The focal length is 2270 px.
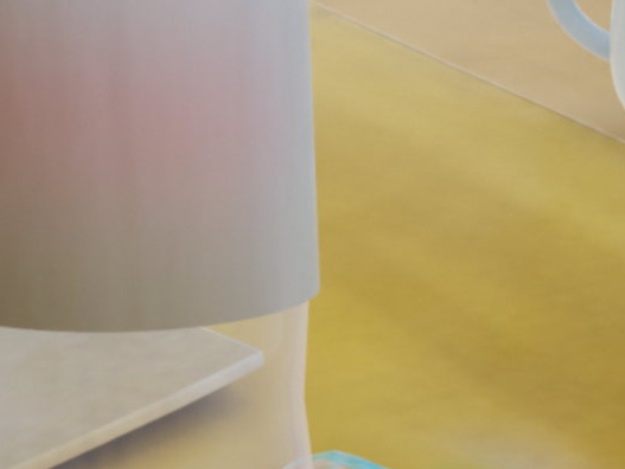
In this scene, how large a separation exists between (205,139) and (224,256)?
0.02 m

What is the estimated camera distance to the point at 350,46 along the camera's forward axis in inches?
33.41

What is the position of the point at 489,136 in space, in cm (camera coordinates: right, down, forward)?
(5.7, -3.2, 74.0)

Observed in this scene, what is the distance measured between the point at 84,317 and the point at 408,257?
13.46 inches

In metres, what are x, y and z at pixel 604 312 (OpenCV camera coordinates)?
(0.077, 0.020, 0.595)

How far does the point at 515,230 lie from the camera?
0.66 m

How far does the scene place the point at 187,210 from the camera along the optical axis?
300 millimetres

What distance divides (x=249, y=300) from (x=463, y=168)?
15.93 inches

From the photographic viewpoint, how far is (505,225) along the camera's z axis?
660 mm

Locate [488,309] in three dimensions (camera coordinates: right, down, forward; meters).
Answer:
(0.046, 0.020, 0.599)

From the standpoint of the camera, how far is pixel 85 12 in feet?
0.94

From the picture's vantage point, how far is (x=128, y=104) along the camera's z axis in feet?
0.96

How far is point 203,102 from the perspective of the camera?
0.975 ft

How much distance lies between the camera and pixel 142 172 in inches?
11.65

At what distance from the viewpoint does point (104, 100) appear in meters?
0.29
